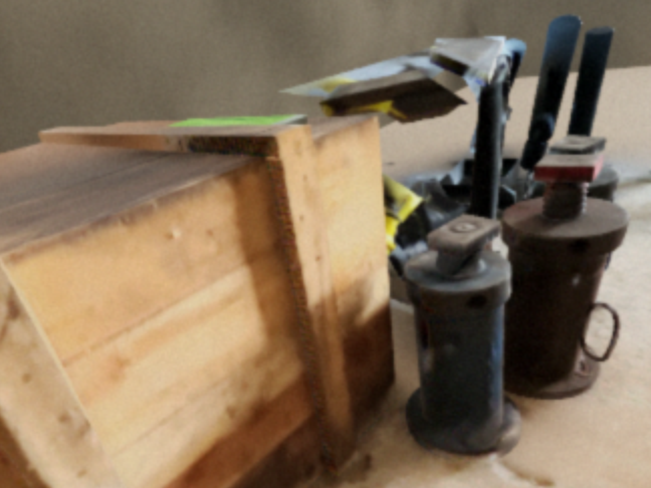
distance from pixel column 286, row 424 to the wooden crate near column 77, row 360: 241 mm
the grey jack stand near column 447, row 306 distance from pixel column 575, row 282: 174 mm
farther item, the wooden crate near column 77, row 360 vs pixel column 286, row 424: pixel column 286, row 424
